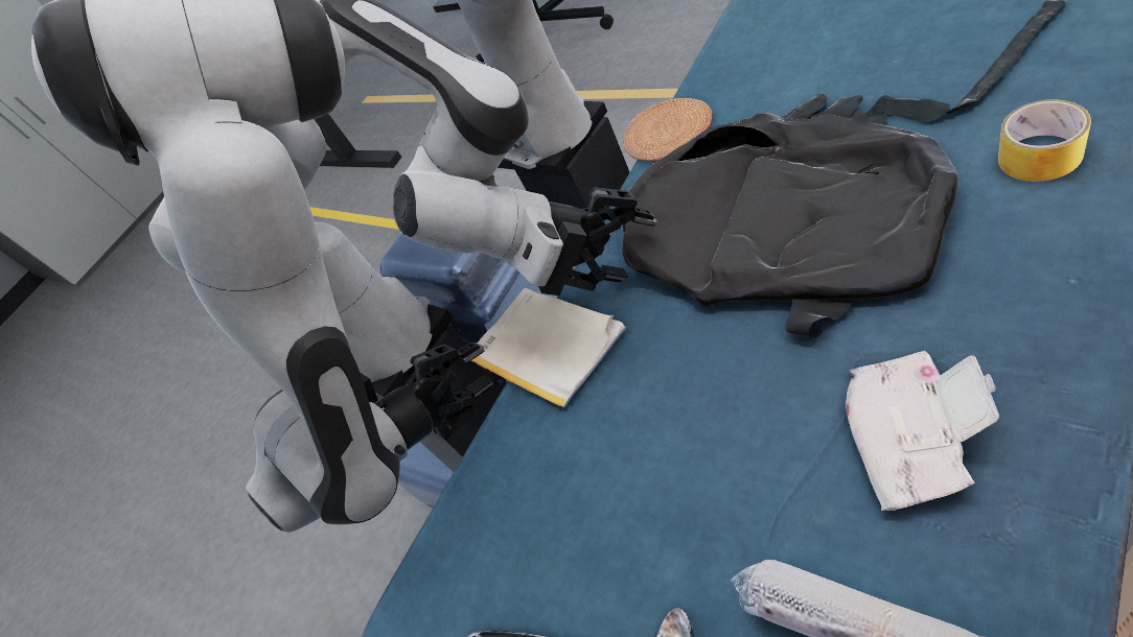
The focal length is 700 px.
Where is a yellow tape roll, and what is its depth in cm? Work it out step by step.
Location: (1018, 125)
Opposite edges: (1039, 181), (1049, 99)
Apparent size = sqrt((1049 - 1039)**2 + (181 - 99)**2) = 83 px
Real size ~ 10.3 cm
Depth = focal length * real size / apparent size = 700 * 10.3 / 83 = 86.9 cm
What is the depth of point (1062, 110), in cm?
85.5
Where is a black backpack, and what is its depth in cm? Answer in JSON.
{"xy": [801, 180], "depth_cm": 97.8}
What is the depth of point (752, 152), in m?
1.040
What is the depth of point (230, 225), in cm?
53.0
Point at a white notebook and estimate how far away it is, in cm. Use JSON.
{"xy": [524, 354], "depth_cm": 100.7}
